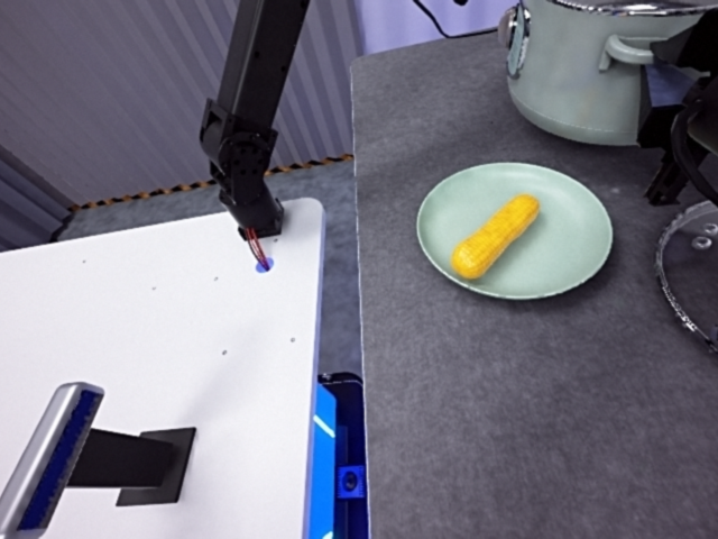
Give the depth of the yellow corn at pixel [468, 262] relative to the camera.
31.2cm
The surface at [604, 504] or the surface at [590, 198], farther from camera?
the surface at [590, 198]
how far away is the surface at [79, 27] from the camera in this shot
130.4cm
